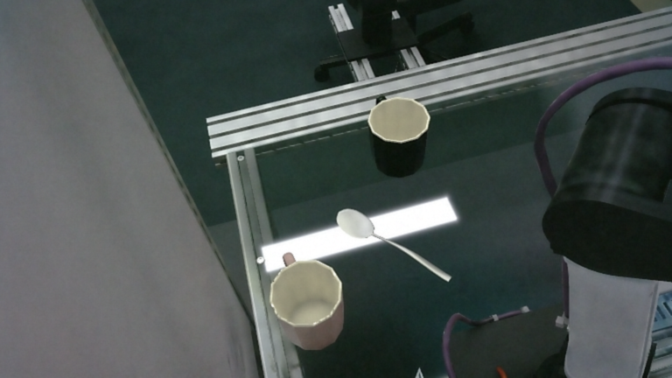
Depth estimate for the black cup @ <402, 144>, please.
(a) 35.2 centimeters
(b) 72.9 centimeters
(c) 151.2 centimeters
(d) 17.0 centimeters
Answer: (b)
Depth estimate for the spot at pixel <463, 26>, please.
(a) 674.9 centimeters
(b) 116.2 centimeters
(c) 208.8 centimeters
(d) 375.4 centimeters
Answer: (c)
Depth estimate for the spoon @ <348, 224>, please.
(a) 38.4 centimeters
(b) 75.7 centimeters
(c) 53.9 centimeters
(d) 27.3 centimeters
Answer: (b)
